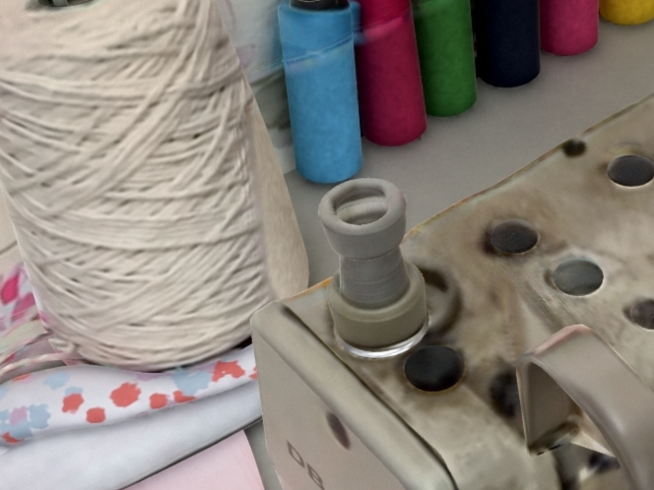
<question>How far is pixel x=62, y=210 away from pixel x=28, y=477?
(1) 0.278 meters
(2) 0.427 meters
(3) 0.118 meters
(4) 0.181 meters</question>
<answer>(3) 0.118 meters</answer>
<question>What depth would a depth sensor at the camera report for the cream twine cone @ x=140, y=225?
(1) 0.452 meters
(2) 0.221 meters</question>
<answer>(1) 0.452 meters</answer>
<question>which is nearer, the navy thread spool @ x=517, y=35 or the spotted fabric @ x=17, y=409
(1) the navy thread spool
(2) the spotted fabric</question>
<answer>(2) the spotted fabric</answer>
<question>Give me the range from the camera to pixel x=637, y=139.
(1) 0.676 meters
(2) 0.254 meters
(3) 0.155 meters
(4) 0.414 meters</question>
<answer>(2) 0.254 meters</answer>
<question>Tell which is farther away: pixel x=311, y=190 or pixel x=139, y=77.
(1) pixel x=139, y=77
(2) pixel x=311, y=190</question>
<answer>(2) pixel x=311, y=190</answer>
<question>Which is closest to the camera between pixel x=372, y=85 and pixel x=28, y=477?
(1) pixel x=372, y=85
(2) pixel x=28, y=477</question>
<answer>(2) pixel x=28, y=477</answer>
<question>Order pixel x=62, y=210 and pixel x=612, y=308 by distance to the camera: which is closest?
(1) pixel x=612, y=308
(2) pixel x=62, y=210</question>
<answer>(1) pixel x=612, y=308</answer>
